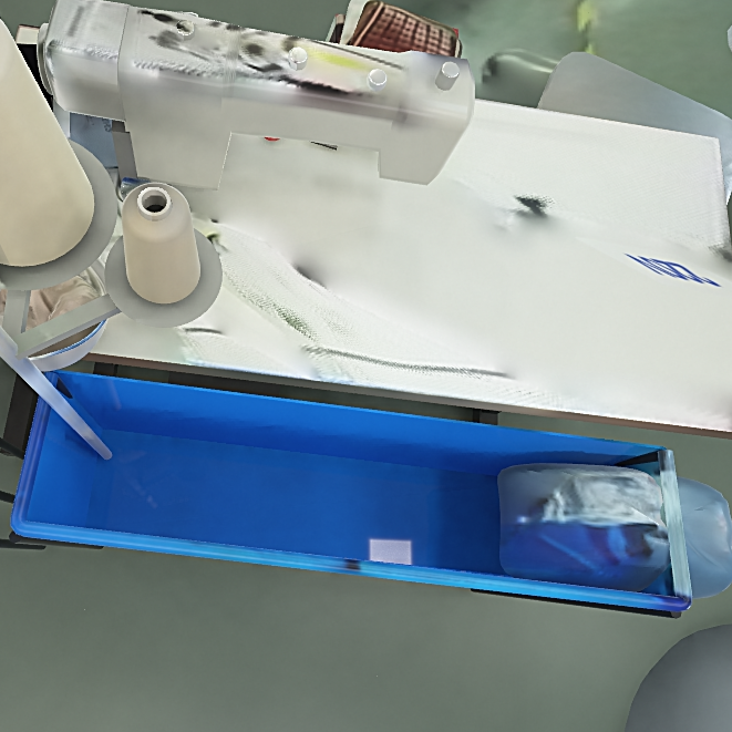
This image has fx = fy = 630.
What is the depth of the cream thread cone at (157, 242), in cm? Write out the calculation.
Physical size ~ 6.2 cm
Opposite edges: (124, 246), (195, 239)
Size in the image = sqrt((195 - 124)**2 + (246 - 239)**2) = 71 px
Depth = focal length * physical size / size in the image = 630 * 6.2 / 71 = 55.0 cm
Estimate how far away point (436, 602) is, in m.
1.61
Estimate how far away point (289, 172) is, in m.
1.01
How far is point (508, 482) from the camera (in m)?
1.08
